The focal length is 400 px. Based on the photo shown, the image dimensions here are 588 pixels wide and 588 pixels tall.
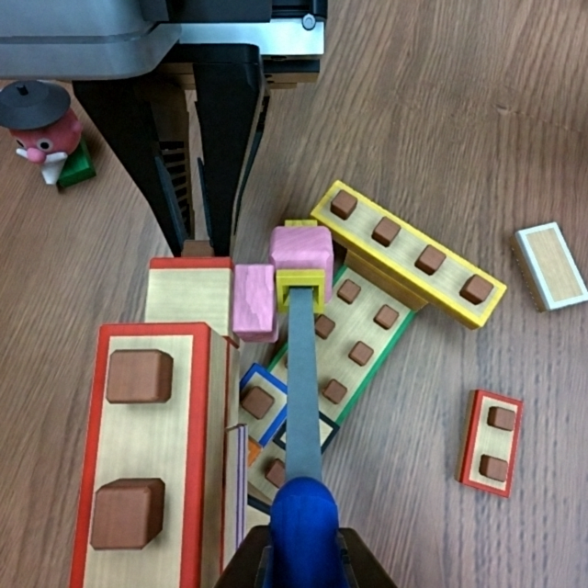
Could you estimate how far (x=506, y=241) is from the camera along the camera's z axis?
32.2cm

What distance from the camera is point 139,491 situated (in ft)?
0.304

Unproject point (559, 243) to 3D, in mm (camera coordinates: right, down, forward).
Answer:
(201, -38, 304)

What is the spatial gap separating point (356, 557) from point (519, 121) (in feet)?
1.276

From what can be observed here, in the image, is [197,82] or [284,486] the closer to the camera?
[284,486]

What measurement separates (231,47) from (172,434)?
11.2 centimetres

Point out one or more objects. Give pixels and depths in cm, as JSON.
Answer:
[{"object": "long red-edged brick", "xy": [135, 417], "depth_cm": 10.7}, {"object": "wooden block", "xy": [357, 268], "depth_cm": 28.9}, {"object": "yellow-edged brick", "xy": [337, 210], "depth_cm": 25.3}, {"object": "pink yellow toy", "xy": [252, 307], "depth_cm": 15.0}]

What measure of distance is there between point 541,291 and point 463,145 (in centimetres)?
14.0

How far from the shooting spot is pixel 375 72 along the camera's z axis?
1.198 feet

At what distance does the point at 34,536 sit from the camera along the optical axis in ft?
0.900

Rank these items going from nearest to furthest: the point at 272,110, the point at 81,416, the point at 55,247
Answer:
the point at 81,416 < the point at 55,247 < the point at 272,110

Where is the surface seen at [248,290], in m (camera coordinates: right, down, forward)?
(-0.017, -0.001, 0.152)

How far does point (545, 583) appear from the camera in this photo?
26.3cm

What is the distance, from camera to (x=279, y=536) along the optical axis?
83 mm

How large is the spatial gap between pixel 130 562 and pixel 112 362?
0.161 feet

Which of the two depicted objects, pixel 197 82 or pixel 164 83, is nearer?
pixel 197 82

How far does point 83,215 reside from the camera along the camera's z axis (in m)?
0.334

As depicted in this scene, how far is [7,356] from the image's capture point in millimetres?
305
